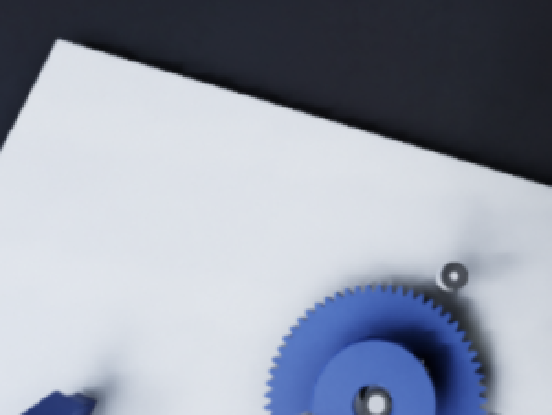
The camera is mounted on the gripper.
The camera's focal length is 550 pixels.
Q: Which lies at the greater depth: the surface at (55, 57) or the surface at (290, 296)?
A: Of the pair the surface at (55, 57) and the surface at (290, 296), the one farther out is the surface at (55, 57).
Q: So how far away from us is the surface at (66, 67) in this picture? Answer in centimetres.
A: The surface at (66, 67) has a depth from the camera of 20.6 cm.
Q: Can you tell if the surface at (176, 105) is more than 9.3 cm away from the camera?
A: Yep
Q: How far does the surface at (180, 239) lie from the point of view of this shot? Answer in centimetres.
A: The surface at (180, 239) has a depth from the camera of 18.7 cm.
Q: Tell me the distance from the viewpoint to the surface at (131, 50). Answer in centimetres.
A: In this image, the depth of the surface at (131, 50) is roughly 21.0 cm.
Q: Give me the range from the camera to the surface at (109, 397). Answer in centimetres.
A: The z-distance from the camera to the surface at (109, 397) is 18.3 cm.
Q: The surface at (109, 397) and the surface at (290, 296): distance? Answer in centimetres.
A: As the crow flies, the surface at (109, 397) to the surface at (290, 296) is 6.0 cm.
